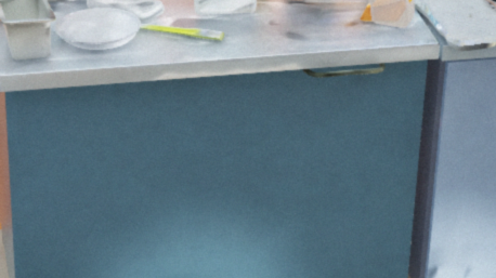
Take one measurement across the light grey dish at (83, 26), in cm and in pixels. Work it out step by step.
Actual span ≈ 18.7 cm
Edge pixels: (54, 28), (139, 28)
Span in the image = 139 - 54 = 85 px
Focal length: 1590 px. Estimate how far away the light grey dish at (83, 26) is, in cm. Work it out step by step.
Distance = focal length × actual span / span in the image = 1590 × 18.7 / 85 = 349.8 cm
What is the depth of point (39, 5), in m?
3.479
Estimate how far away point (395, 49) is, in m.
3.566
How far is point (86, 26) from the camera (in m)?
3.552
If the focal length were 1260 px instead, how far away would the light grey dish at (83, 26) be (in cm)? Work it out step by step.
Distance = focal length × actual span / span in the image = 1260 × 18.7 / 85 = 277.2 cm
